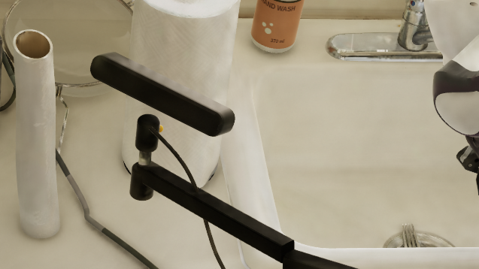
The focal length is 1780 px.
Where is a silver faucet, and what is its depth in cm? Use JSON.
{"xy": [351, 43], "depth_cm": 262.3}
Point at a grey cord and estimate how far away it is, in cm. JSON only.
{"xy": [65, 167], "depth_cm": 231.0}
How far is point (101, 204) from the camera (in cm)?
231.5
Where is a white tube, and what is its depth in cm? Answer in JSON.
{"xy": [41, 210], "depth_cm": 222.2}
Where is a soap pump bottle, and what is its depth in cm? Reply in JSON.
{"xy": [284, 19], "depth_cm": 255.8}
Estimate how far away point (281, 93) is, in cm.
260.7
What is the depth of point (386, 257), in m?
2.266
